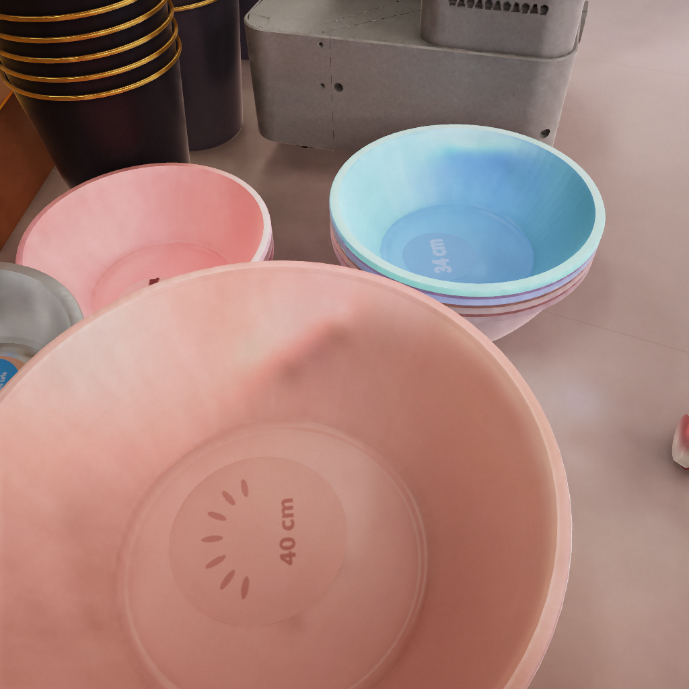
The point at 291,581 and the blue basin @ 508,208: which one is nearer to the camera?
the point at 291,581

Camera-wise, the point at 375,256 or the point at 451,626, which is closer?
the point at 451,626

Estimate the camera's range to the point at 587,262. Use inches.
29.5 in

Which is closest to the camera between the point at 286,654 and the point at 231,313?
the point at 286,654

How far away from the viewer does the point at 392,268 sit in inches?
28.5 in

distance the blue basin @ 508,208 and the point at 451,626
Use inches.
25.3 in

